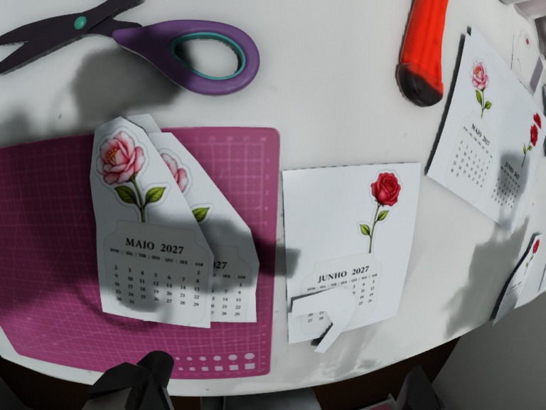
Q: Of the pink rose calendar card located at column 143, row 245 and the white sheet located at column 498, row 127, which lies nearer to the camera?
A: pink rose calendar card
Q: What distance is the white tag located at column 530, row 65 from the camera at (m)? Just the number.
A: 0.176
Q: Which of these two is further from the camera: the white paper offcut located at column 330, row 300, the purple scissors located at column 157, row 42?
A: white paper offcut
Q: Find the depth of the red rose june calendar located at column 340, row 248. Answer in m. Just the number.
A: 0.184
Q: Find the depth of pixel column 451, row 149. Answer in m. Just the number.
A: 0.177
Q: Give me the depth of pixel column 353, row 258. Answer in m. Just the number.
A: 0.190
